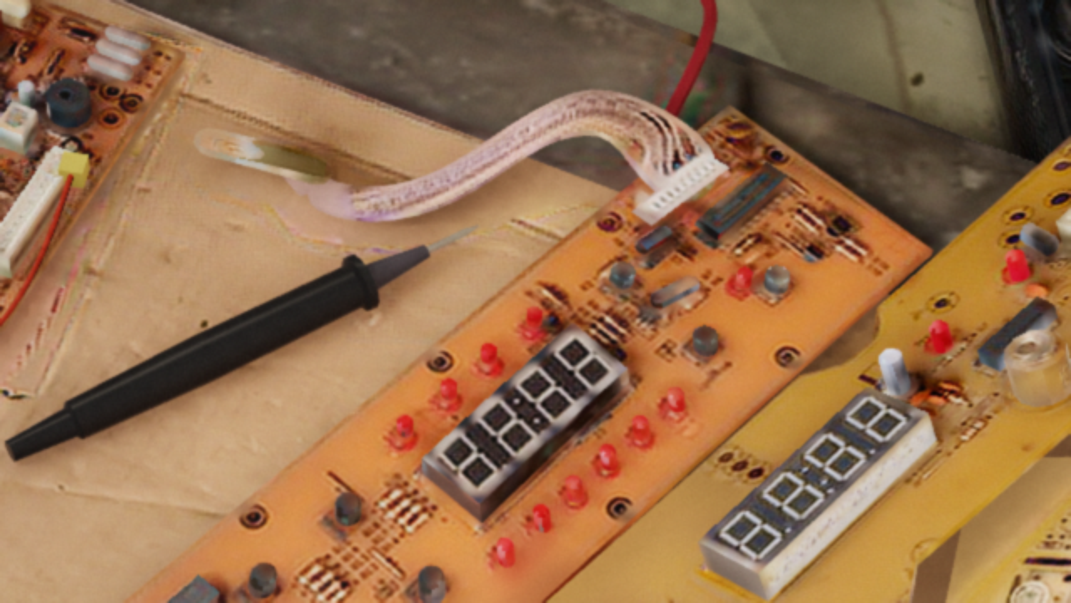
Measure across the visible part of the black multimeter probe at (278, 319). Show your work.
True size ~ 12.2 cm
Edge pixels: (5, 443), (471, 232)
Size in pixels = sqrt((471 - 5)**2 + (443 - 232)**2) = 512 px
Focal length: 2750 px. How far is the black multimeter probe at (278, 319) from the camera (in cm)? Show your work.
Depth = focal length * true size / size in pixels = 2750 * 12.2 / 512 = 65.5 cm
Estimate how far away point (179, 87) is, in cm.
68.8
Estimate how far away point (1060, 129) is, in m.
0.839
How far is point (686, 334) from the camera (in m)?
0.648
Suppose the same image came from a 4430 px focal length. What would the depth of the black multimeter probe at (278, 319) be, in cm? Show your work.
Depth = focal length * true size / size in pixels = 4430 * 12.2 / 512 = 105.6 cm
